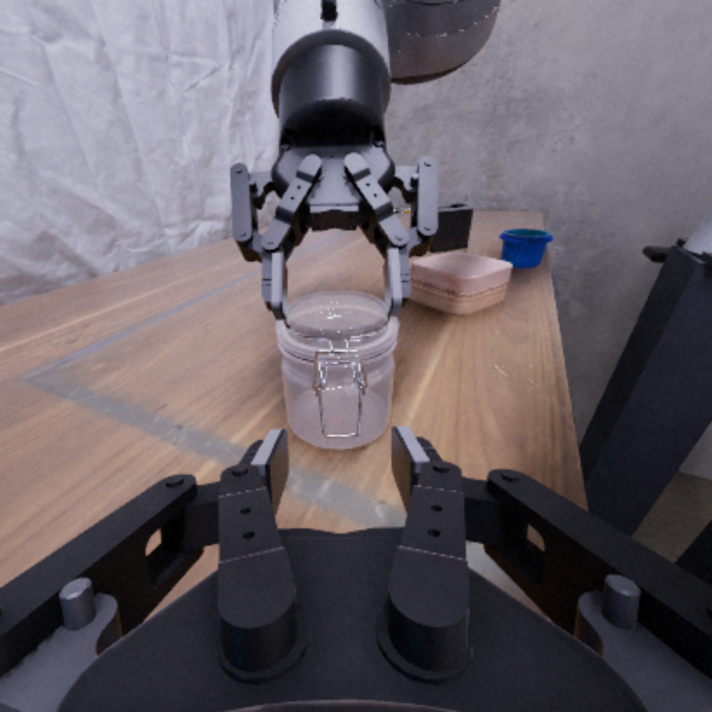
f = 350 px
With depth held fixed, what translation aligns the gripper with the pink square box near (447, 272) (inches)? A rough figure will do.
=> right 5 inches; up 4 inches
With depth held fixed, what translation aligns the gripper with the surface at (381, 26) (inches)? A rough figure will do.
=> right 1 inch; up 10 inches
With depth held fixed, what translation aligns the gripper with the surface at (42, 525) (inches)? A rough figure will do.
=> left 7 inches; down 2 inches
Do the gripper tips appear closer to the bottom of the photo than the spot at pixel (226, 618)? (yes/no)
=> no
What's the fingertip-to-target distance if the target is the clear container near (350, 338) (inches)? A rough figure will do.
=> around 3 inches
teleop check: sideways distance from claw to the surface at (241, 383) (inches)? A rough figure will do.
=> left 3 inches
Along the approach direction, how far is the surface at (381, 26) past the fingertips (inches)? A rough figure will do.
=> around 6 inches
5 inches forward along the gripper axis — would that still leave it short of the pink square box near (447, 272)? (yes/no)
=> yes
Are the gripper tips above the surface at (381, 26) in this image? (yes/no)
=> no
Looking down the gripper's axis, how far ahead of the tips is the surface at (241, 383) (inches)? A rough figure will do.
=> around 7 inches
